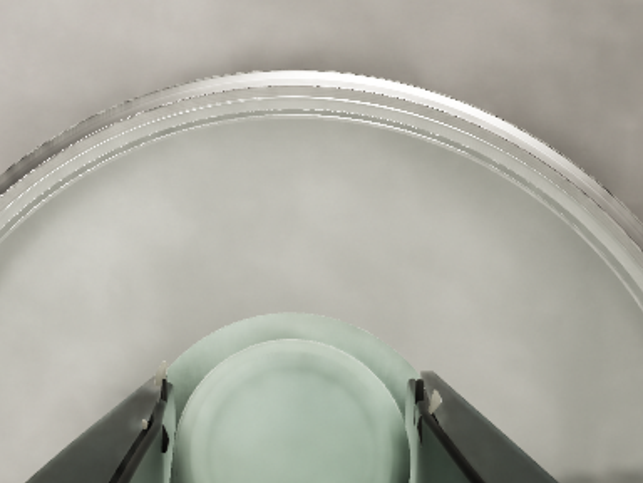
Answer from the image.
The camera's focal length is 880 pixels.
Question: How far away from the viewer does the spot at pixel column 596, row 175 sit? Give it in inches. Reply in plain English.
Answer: Along the camera's viewing axis, the spot at pixel column 596, row 175 is 7.9 inches out.

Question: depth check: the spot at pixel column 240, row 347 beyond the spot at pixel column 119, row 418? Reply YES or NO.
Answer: YES

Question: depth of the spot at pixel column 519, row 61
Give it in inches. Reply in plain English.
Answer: The camera is separated from the spot at pixel column 519, row 61 by 8.2 inches.

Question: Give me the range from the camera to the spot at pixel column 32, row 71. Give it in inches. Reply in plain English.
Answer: The estimated depth of the spot at pixel column 32, row 71 from the camera is 8.0 inches.

